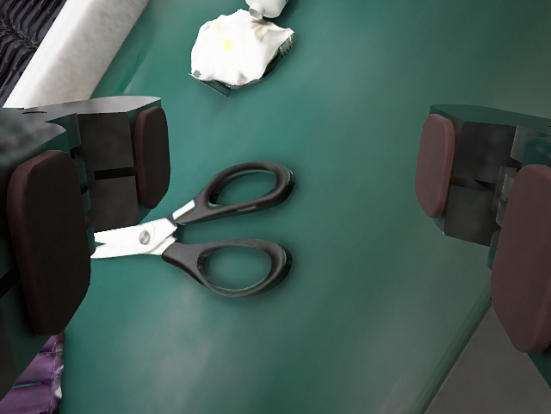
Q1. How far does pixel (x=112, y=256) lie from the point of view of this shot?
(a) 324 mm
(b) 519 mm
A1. (a)

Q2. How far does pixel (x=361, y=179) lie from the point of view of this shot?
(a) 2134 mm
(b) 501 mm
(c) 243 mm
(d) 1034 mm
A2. (c)

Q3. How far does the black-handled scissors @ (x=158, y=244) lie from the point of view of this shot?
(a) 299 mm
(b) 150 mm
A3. (a)

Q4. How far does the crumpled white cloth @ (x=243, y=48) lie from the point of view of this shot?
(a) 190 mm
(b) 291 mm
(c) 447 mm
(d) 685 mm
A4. (b)

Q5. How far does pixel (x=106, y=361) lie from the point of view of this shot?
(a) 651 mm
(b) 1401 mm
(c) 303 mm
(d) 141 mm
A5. (c)

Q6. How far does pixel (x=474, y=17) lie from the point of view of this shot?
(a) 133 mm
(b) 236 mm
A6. (b)

